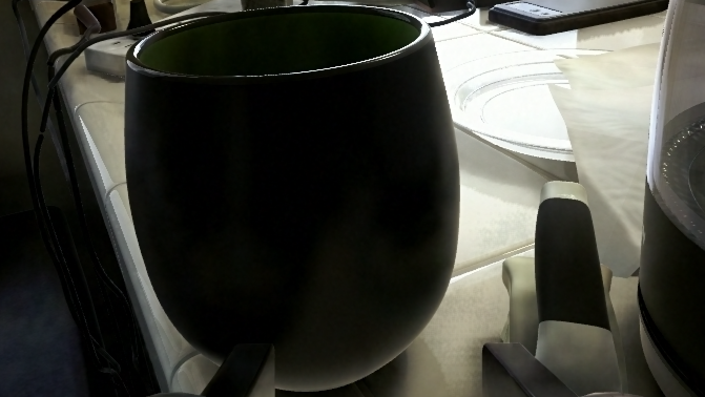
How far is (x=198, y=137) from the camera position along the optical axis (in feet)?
0.521

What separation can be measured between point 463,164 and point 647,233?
0.166 meters

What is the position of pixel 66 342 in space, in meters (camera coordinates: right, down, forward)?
(-0.330, 0.167, 0.761)

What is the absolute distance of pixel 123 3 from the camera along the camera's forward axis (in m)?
0.827

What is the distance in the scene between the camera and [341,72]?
6.11 inches

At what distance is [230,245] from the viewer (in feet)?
0.541

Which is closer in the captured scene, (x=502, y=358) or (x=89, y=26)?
(x=502, y=358)

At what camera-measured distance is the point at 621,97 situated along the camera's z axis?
1.232 feet

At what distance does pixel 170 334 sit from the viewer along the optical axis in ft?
0.781

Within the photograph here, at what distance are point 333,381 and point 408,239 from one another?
5.3 centimetres

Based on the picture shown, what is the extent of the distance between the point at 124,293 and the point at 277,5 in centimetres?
90.6

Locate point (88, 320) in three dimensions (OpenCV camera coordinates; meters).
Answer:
(-0.323, 0.150, 0.805)

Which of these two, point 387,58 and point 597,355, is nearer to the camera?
point 597,355

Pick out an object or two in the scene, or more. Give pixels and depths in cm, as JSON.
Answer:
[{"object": "black mug", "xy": [258, 139], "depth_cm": 15.5}, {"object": "black phone", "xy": [618, 2], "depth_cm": 61.7}]

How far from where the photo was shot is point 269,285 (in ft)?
0.551

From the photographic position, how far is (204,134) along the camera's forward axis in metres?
0.158

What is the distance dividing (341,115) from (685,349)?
115 millimetres

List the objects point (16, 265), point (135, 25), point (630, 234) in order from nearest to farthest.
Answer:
1. point (630, 234)
2. point (135, 25)
3. point (16, 265)
